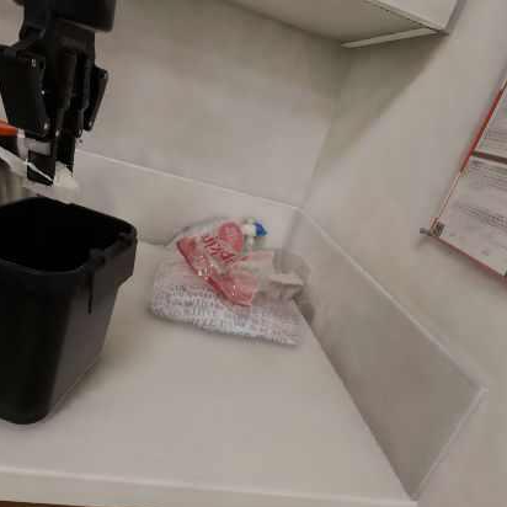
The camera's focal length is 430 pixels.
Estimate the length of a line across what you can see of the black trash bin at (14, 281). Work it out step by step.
True size ≈ 23.1 cm
Edge pixels: (30, 196), (49, 413)
Apparent size = √((49 − 30)² + (413 − 196)²) = 218 px
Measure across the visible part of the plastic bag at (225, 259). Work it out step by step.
True size ≈ 20.6 cm
Edge pixels: (183, 237), (290, 292)
Apparent size = √((290 − 183)² + (292 − 237)²) = 120 px
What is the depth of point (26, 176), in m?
0.377
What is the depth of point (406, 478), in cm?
46.7
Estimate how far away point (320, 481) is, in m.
0.442
